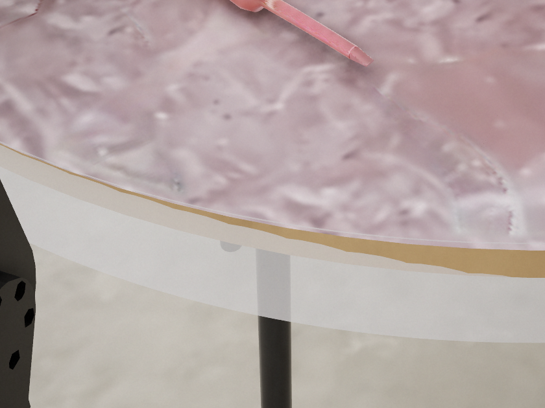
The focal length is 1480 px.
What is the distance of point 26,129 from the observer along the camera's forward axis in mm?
669

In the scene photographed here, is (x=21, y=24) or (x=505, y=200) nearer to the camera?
(x=505, y=200)

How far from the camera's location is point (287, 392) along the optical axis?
1144 millimetres

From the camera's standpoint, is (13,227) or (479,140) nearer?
(13,227)

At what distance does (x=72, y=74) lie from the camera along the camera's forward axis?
2.265 ft

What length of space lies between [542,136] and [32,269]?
0.27m

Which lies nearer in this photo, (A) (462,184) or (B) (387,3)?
(A) (462,184)

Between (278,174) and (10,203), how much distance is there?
0.703 ft

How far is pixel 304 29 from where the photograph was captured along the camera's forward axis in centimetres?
68.4

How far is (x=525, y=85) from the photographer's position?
2.178ft

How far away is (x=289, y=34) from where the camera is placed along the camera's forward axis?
698 mm

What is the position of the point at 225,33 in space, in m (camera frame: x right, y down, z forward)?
(-0.022, -0.081, 0.702)

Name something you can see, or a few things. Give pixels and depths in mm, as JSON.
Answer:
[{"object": "screwdriver", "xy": [277, 4], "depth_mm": 691}]

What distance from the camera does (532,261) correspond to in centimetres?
60.7

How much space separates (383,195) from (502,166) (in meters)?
0.05

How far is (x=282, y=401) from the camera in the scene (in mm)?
1148

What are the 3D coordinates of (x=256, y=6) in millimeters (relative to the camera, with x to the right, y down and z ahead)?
(-7, -94, 698)

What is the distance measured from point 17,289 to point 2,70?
268 mm
